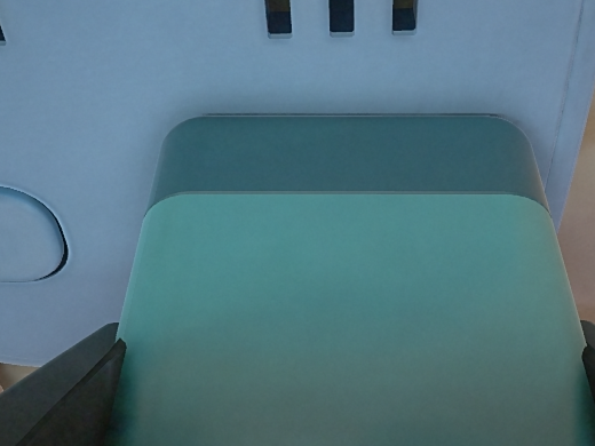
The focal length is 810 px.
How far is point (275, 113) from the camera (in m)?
0.089
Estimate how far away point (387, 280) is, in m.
0.070
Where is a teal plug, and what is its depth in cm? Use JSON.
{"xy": [348, 420], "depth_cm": 6.0}
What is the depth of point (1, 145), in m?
0.092
